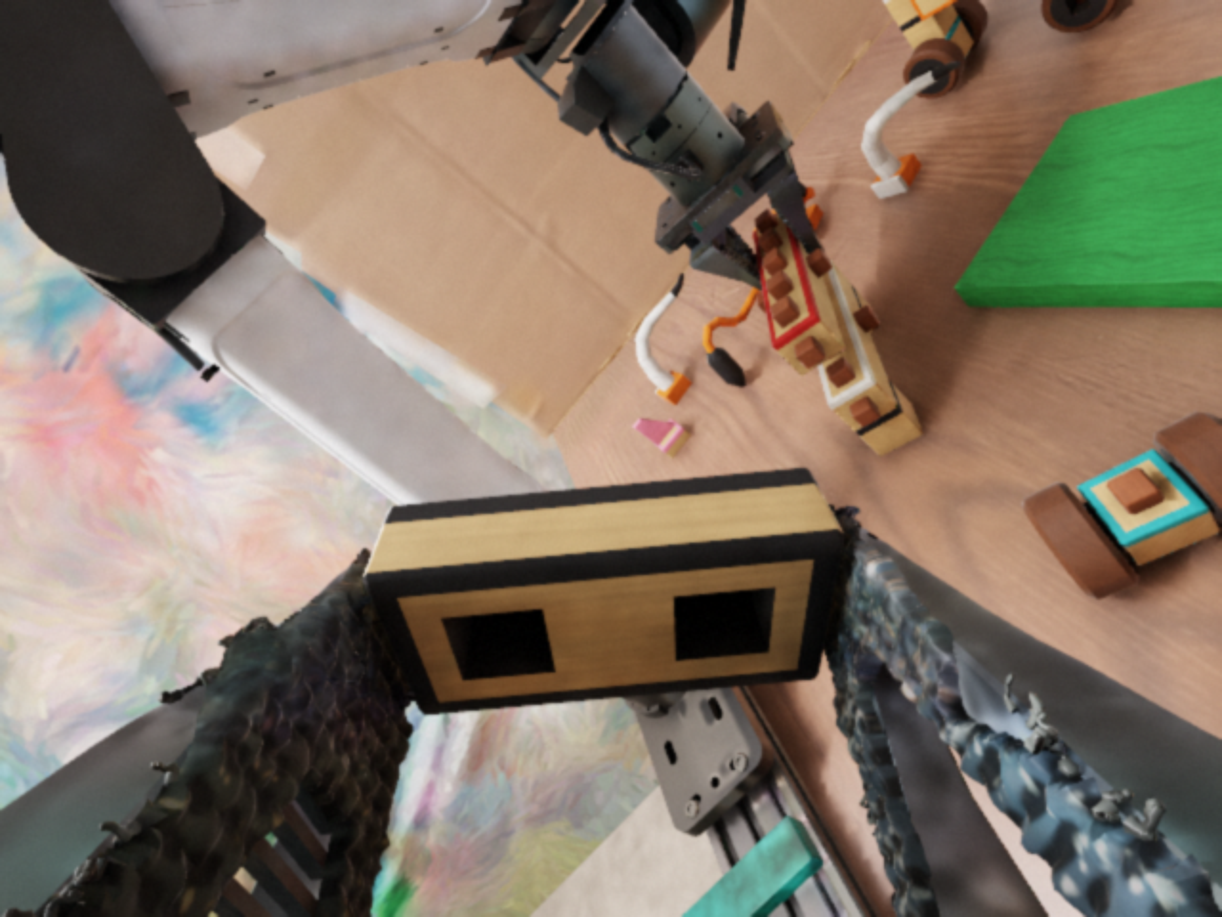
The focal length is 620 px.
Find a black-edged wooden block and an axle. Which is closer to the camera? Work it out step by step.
Black-edged wooden block: at (610, 562), depth ≈ 8.0 cm
Axle: at (1152, 501), depth ≈ 24.9 cm
Comparison: 8.0 < 24.9
Closer to the camera: black-edged wooden block
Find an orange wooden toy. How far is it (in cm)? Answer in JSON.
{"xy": [726, 362], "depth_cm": 57.8}
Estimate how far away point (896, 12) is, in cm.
58.7
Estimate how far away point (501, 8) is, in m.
0.315
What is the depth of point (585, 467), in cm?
77.5
